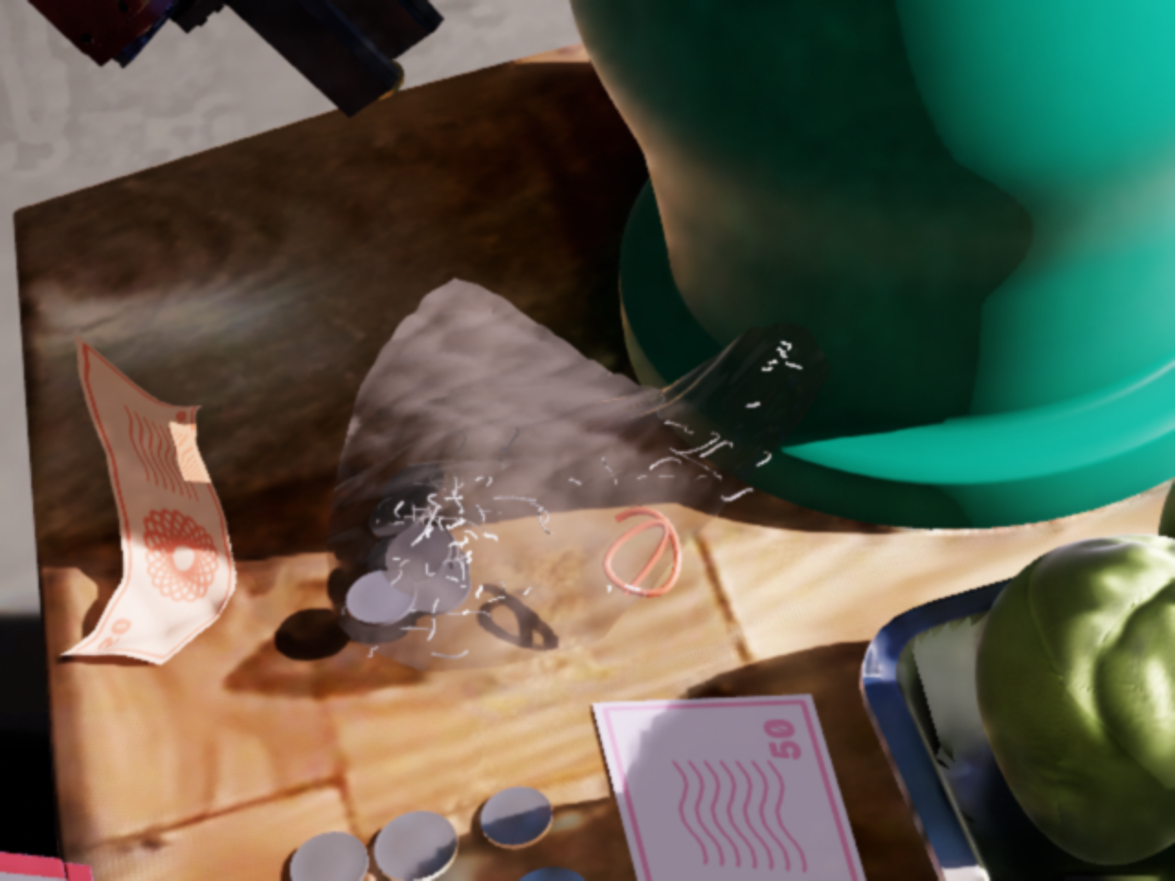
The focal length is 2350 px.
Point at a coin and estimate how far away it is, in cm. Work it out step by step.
Pixel: (505, 828)
Edge pixels: (483, 828), (550, 806)
Span in the image = sqrt((550 - 483)^2 + (828 - 806)^2) = 71 px
True span: about 2.2 cm
Depth = focal length * true span / span in the image = 2350 * 2.2 / 71 = 72.8 cm
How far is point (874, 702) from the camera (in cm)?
69.6
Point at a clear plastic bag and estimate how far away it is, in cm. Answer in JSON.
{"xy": [437, 512], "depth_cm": 80.6}
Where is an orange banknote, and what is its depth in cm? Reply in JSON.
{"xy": [182, 575], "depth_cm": 83.6}
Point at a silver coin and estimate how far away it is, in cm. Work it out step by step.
Pixel: (412, 854)
Edge pixels: (374, 846), (458, 846)
Span in the image = 458 - 374 = 84 px
True span: about 2.7 cm
Depth = focal length * true span / span in the image = 2350 * 2.7 / 84 = 75.5 cm
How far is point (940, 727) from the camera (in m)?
0.732
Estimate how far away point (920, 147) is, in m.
0.697
